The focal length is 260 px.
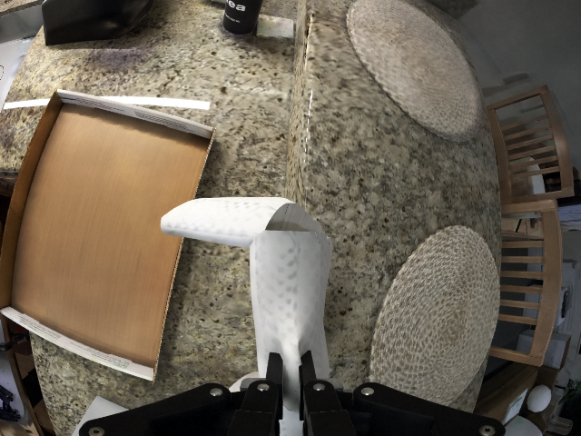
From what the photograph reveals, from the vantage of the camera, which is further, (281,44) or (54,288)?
(281,44)

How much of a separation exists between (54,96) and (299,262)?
0.505 metres

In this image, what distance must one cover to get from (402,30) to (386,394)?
2.004 ft

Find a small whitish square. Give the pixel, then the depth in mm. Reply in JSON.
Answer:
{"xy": [271, 24], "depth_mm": 450}

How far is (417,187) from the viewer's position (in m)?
0.383

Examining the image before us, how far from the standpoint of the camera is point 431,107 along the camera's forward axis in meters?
0.411

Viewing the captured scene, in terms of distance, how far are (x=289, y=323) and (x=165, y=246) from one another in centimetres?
31.1

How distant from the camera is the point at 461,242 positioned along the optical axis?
0.403m

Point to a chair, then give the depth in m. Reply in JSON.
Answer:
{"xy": [551, 288], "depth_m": 0.452}

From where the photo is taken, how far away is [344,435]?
0.053 meters

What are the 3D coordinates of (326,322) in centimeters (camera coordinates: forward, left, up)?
(31.8, -4.6, -13.4)

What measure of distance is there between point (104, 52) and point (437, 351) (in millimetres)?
844

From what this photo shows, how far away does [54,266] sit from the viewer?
1.006ft

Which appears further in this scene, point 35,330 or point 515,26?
point 515,26

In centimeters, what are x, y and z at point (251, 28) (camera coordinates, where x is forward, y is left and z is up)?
(43.2, 8.0, 38.5)

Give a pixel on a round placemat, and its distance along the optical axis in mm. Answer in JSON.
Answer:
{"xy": [432, 95], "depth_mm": 418}

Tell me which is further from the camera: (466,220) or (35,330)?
(466,220)

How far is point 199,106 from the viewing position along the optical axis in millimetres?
407

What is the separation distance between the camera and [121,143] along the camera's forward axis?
0.360 m

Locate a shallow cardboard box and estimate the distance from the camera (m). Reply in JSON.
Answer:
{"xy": [113, 255], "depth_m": 0.345}

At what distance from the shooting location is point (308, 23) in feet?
1.193
